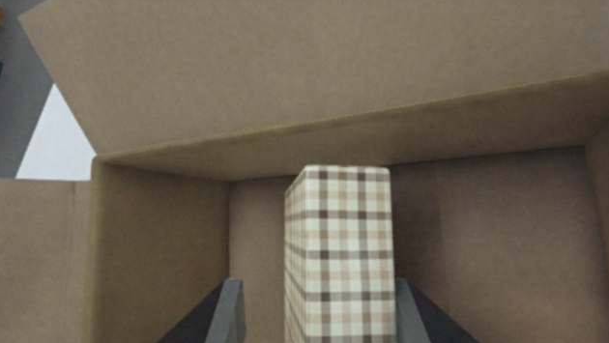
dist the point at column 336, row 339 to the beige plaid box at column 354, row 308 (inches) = 0.4
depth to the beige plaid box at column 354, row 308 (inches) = 4.8
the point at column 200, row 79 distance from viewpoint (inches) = 5.4
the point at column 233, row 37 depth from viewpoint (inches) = 4.8
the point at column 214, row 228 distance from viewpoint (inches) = 9.9
